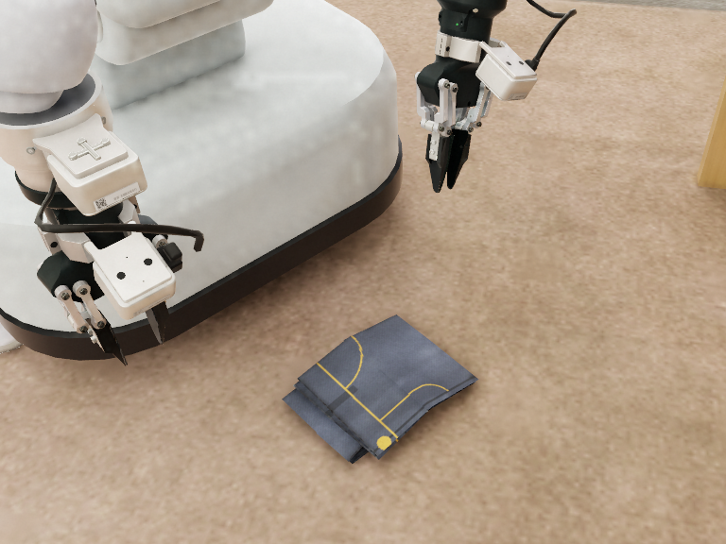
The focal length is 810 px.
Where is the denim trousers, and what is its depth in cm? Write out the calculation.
Location: (398, 359)
Edges: (319, 435), (432, 341)
Span in the image = √((432 − 319)² + (435 − 341)²) = 147 px
Real span ≈ 18.5 cm
Distance = focal length × real span ÷ span in the image = 810 × 18.5 ÷ 147 = 101.9 cm
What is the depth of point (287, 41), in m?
1.029
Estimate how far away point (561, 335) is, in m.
1.047
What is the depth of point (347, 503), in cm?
87.9
